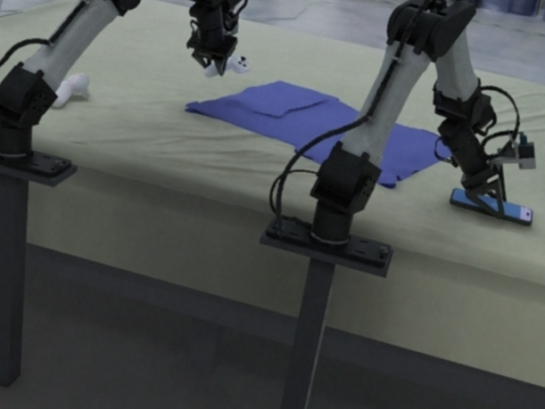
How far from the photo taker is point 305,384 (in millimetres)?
1345

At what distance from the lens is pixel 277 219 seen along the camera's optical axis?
122.9cm

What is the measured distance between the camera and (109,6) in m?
1.374

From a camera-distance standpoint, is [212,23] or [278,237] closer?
[278,237]

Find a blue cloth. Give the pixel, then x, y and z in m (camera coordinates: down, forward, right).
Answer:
(271, 101), at (-0.256, 1.890, -0.002)

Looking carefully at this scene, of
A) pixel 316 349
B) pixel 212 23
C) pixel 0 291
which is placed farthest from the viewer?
pixel 212 23

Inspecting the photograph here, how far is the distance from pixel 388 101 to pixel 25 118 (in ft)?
2.000

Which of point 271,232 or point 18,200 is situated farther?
point 18,200

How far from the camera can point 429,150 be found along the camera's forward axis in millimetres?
1759

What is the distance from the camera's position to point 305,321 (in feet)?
4.257

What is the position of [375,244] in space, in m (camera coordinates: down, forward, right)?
(0.065, 1.257, 0.169)

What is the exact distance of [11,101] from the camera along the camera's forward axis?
1.307 metres

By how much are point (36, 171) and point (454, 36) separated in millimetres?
736

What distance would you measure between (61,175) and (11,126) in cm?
11.9

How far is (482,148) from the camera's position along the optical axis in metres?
1.443

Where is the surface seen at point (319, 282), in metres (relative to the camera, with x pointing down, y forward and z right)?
(0.127, 1.263, 0.078)

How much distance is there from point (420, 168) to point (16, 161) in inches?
32.48

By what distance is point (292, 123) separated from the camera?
5.863ft
